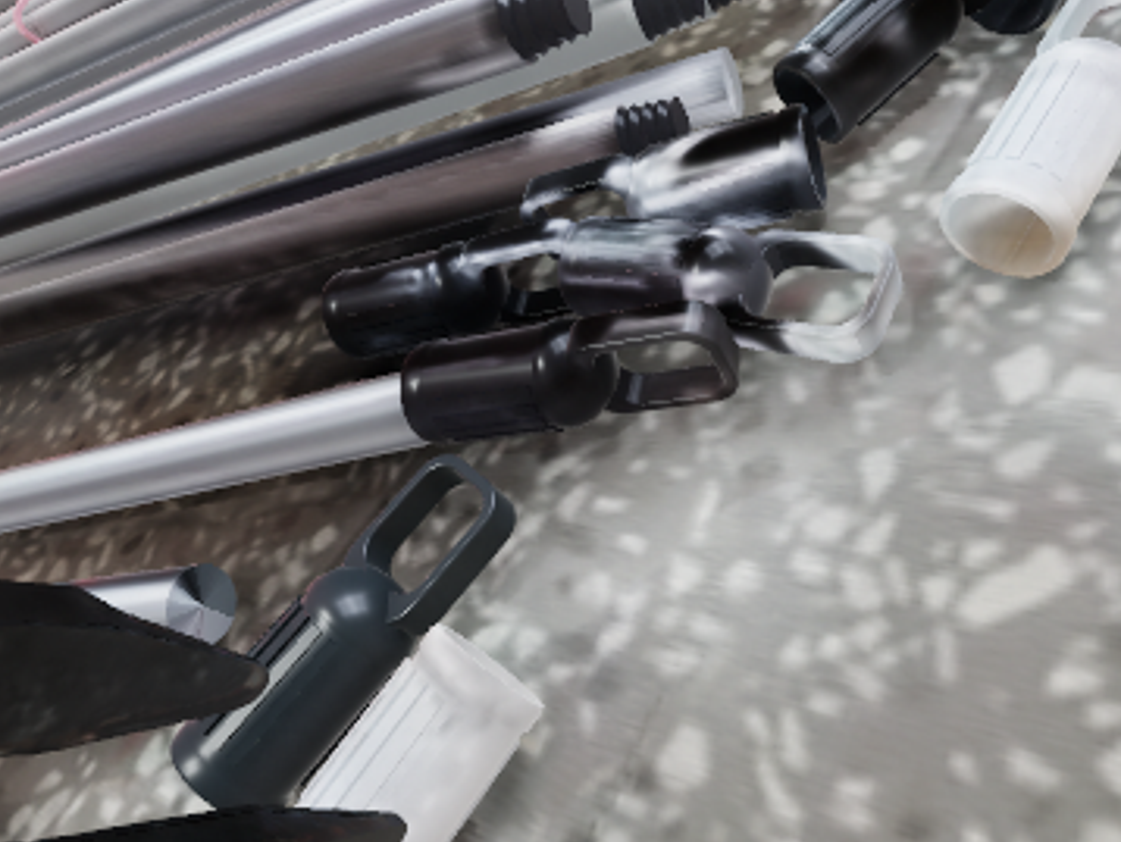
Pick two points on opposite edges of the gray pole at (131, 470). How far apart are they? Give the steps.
Physical size ≈ 1.9 cm
Edge pixels: (125, 441), (138, 503)
Size in the image = sqrt((138 - 125)^2 + (503 - 441)^2) = 63 px
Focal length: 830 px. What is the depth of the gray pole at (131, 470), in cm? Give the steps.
Distance from the camera = focal length * physical size / size in the image = 830 * 1.9 / 63 = 25.0 cm
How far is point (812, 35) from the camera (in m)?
0.219
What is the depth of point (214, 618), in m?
0.216
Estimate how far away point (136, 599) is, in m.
0.210
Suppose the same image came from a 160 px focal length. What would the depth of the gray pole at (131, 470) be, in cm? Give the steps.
Distance from the camera = focal length * physical size / size in the image = 160 * 1.9 / 63 = 4.8 cm
